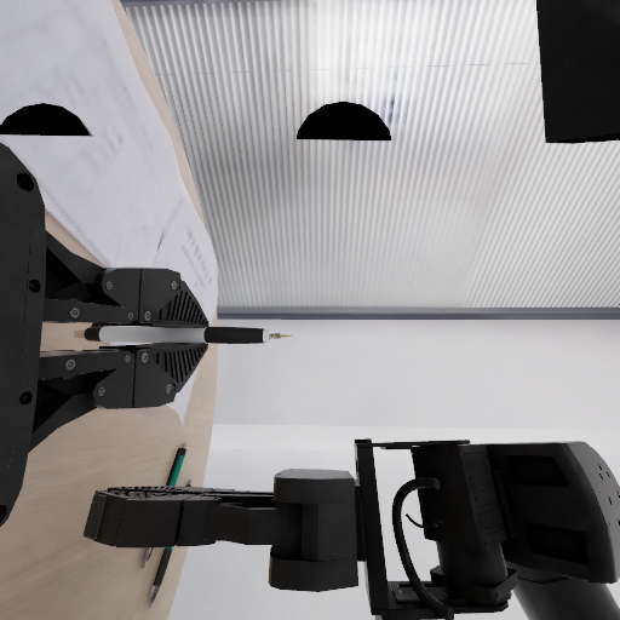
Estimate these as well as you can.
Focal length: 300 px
(1) What's the distance to the green pen at x=166, y=558 from the camera position?
Options: 640 millimetres | 399 millimetres
Solution: 399 millimetres
(2) what is distance of the black grip sleeve at x=240, y=334 to the camera
Options: 189 millimetres | 336 millimetres
Solution: 189 millimetres
(3) How big is the depth gap between point x=580, y=321 and point x=13, y=199?
Options: 4454 millimetres | 8253 millimetres | 1297 millimetres | 2404 millimetres
Solution: 1297 millimetres
